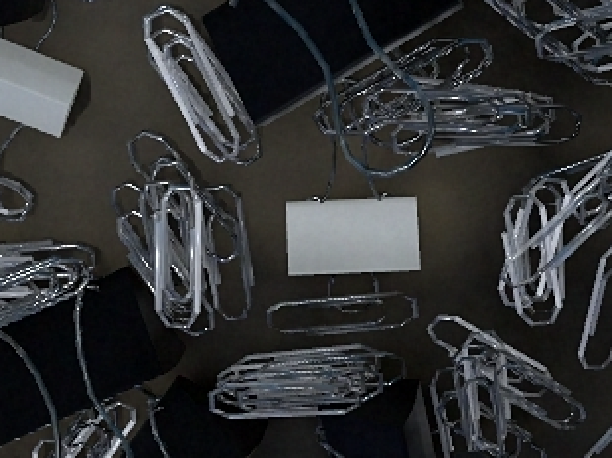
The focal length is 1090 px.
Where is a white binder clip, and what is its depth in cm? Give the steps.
Position in the image: (368, 247)
Opposite edges: (304, 201), (414, 270)
Size in pixels = sqrt((414 - 304)**2 + (270 - 201)**2) = 130 px
Actual size ~ 2.0 cm
Distance = focal length * actual size / size in pixels = 1090 * 2.0 / 130 = 16.8 cm
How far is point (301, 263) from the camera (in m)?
0.17
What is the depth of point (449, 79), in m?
0.15
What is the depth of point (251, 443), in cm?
18.0
